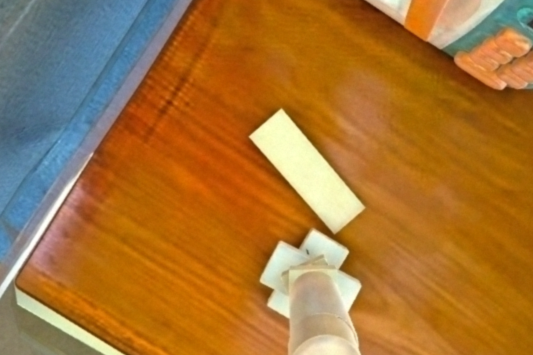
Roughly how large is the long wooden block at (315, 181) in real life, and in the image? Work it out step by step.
Real size ≈ 9.1 cm
Edges: (265, 122), (349, 221)
Size in the image = √((349 − 265)² + (221 − 122)²) = 130 px
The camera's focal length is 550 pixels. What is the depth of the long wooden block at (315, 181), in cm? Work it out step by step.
Depth = focal length × real size ÷ size in the image = 550 × 9.1 ÷ 130 = 38.5 cm
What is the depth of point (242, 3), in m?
0.381
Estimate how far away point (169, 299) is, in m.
0.390
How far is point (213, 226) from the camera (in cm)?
38.9
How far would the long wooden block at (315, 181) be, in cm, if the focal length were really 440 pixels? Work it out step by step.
Depth = focal length × real size ÷ size in the image = 440 × 9.1 ÷ 130 = 30.8 cm
